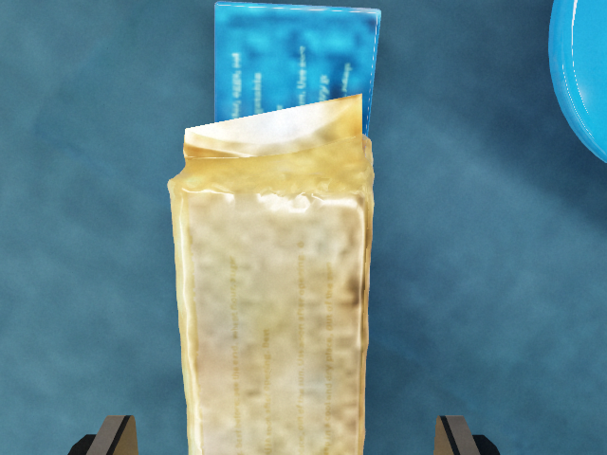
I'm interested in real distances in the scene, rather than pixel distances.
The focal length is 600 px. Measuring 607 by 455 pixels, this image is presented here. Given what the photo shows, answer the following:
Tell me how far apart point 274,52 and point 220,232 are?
64 millimetres

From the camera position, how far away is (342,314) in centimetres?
17.1

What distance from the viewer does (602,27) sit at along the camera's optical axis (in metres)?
0.14

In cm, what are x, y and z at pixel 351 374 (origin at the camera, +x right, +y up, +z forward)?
(1.4, -4.3, 17.7)

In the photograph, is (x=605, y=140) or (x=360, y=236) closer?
(x=605, y=140)

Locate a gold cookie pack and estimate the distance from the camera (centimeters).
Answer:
(264, 259), 16.6 centimeters

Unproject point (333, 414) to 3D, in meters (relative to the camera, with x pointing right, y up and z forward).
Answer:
(0.009, -0.056, 0.181)

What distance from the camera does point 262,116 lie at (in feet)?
0.57

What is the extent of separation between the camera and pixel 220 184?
0.16 metres

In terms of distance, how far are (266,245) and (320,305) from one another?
0.02 metres

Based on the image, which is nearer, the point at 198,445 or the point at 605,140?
the point at 605,140

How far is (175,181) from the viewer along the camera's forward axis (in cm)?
16.3

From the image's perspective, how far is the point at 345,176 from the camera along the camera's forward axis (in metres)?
0.17

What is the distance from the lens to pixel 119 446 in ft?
0.51

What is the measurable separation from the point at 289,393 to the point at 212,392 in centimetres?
2.3

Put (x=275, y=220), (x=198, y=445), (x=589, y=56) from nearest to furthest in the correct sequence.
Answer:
(x=589, y=56) → (x=275, y=220) → (x=198, y=445)

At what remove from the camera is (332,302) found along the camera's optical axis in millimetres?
170

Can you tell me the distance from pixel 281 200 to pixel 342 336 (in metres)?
0.04
